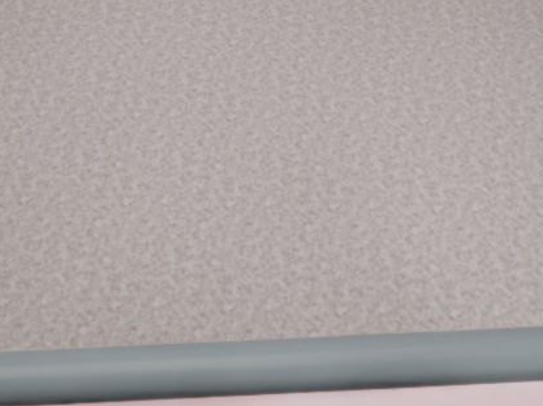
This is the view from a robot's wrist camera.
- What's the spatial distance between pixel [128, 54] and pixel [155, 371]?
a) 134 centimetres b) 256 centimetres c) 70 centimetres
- a)
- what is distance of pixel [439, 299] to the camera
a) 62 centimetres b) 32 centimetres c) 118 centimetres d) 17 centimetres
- c)
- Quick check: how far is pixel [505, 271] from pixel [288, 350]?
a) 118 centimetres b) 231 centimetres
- a)
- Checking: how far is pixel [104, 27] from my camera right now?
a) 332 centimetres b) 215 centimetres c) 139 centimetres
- c)
